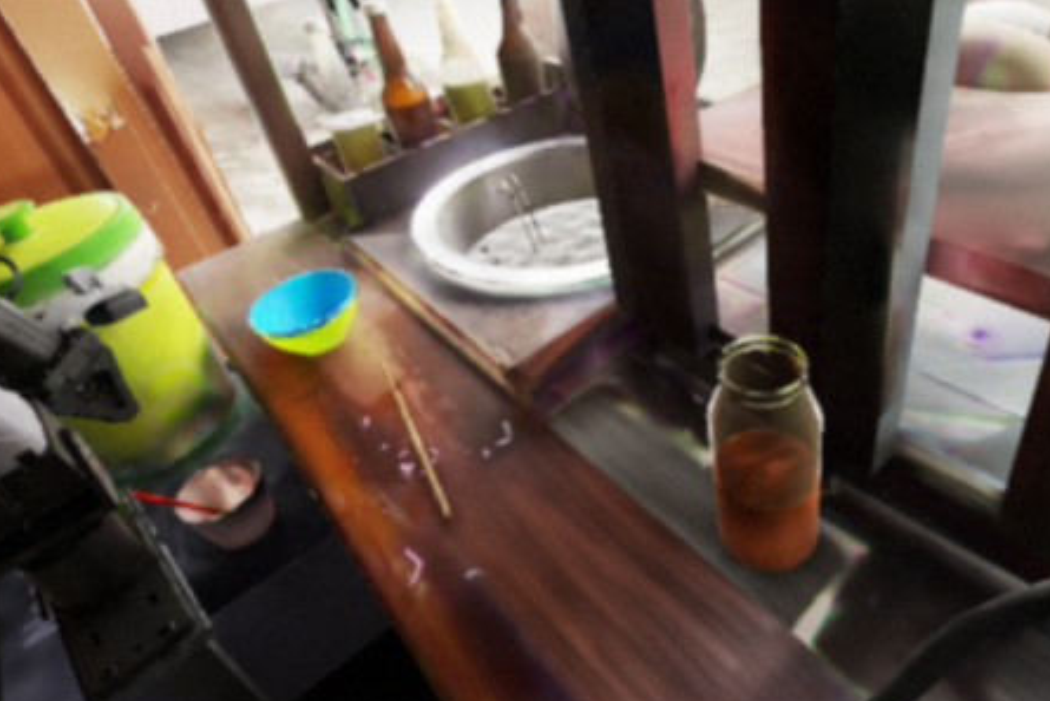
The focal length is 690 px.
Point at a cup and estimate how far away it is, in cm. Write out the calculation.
Location: (232, 485)
Endpoints: (195, 474), (222, 547)
Size in pixels = √((222 − 195)² + (547 − 474)²) = 78 px
Actual size ≈ 8.8 cm
Depth = focal length × actual size / size in pixels = 690 × 8.8 / 78 = 77.8 cm
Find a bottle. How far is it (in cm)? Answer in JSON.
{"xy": [466, 88], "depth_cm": 106.6}
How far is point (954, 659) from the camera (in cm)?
15.1
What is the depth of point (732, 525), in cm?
48.1
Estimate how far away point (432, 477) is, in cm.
60.3
